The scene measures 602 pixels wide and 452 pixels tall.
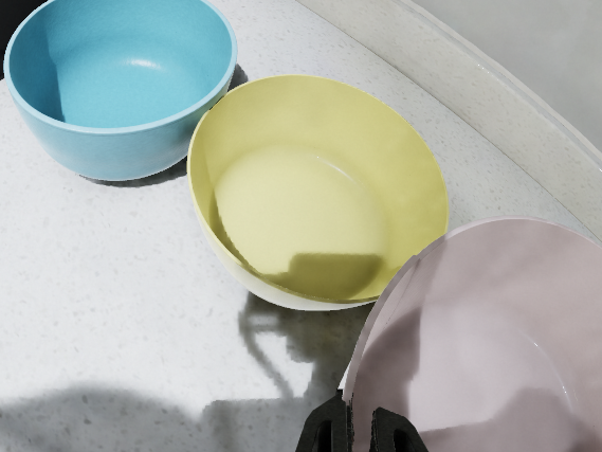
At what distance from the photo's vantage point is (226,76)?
196 mm

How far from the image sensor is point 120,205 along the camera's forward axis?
21.6cm

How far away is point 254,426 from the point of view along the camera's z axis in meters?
0.18

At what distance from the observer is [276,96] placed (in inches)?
8.85

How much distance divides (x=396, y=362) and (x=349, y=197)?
12.9cm

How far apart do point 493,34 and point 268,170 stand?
0.576 feet

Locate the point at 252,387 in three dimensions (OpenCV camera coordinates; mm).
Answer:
(-21, 70, 191)

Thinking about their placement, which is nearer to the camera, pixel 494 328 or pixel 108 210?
pixel 494 328

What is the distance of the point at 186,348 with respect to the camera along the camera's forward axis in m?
0.19

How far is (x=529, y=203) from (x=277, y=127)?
18.1cm

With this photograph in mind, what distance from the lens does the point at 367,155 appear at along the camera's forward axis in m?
0.24

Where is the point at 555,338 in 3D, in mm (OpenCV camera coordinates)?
(89, 40, 143)

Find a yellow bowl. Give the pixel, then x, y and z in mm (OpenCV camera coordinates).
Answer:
(301, 156), at (0, -38, 254)

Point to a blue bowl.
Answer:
(120, 48)

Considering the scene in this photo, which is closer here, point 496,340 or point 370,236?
point 496,340

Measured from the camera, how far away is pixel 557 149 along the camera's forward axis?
27.9 centimetres

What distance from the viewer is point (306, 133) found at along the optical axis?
0.809ft

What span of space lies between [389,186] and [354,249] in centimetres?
3.8

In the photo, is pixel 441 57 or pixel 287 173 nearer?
pixel 287 173
